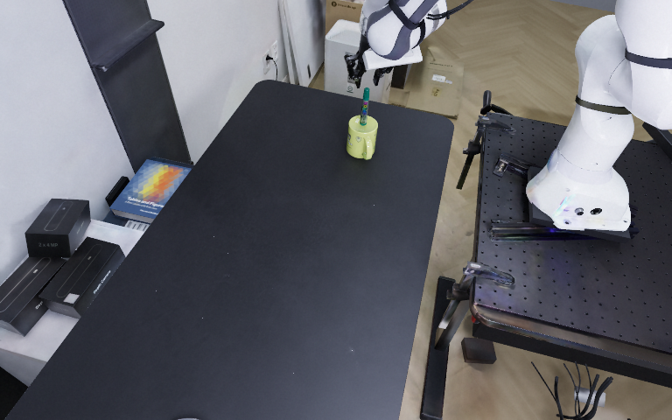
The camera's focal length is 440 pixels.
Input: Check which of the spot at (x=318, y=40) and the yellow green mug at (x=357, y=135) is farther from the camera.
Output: spot at (x=318, y=40)
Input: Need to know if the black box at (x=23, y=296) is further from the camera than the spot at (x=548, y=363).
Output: no
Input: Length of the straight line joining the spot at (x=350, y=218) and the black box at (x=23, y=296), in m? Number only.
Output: 0.85
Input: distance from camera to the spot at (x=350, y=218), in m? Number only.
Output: 1.15
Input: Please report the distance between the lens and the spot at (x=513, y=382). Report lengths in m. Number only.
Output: 1.65
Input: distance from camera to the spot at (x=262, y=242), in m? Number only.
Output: 1.09
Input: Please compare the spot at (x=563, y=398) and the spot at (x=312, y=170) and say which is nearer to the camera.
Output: spot at (x=312, y=170)
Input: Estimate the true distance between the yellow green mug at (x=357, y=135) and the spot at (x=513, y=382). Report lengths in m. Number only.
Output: 1.12
